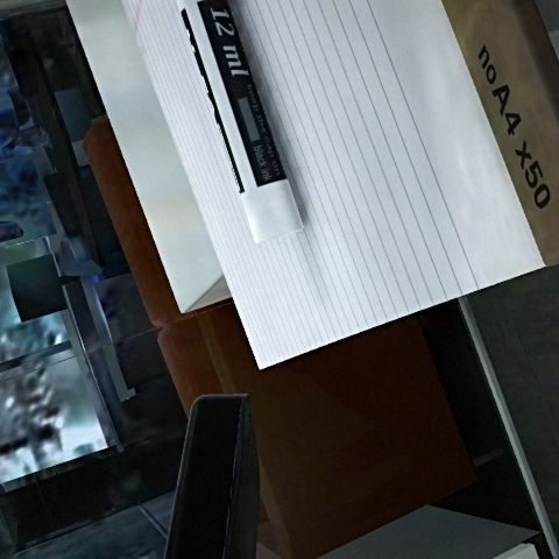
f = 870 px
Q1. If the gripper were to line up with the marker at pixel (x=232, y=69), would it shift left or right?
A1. From the hand's current position, the marker at pixel (x=232, y=69) is to the left.

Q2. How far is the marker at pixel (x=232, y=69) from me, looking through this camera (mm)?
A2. Looking through the camera, the marker at pixel (x=232, y=69) is about 289 mm away.

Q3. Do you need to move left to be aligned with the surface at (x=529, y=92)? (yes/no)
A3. No.

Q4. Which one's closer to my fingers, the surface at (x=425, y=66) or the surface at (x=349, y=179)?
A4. Given the surface at (x=425, y=66) and the surface at (x=349, y=179), the closer one to the gripper is the surface at (x=425, y=66).

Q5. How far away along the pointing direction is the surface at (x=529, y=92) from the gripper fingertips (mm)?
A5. The surface at (x=529, y=92) lies ahead of the gripper tips, along the gripper axis, by 67 mm.

